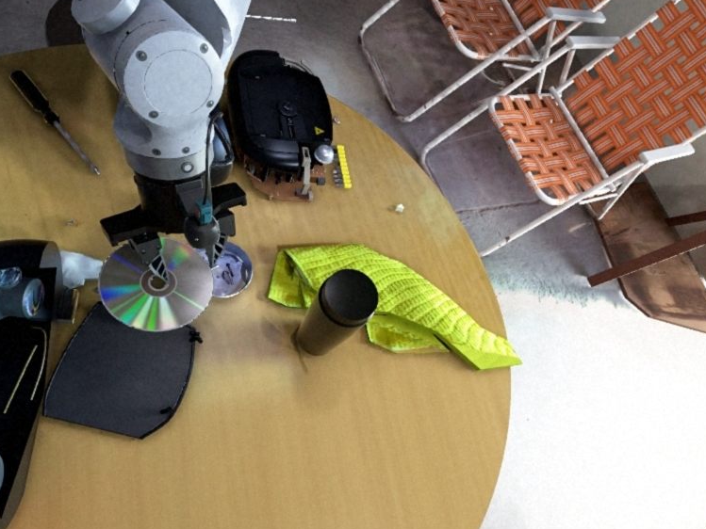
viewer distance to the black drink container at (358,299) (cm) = 56.5
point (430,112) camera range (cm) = 214.1
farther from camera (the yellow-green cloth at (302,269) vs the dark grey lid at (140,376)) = yellow-green cloth
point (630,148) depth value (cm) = 173.9
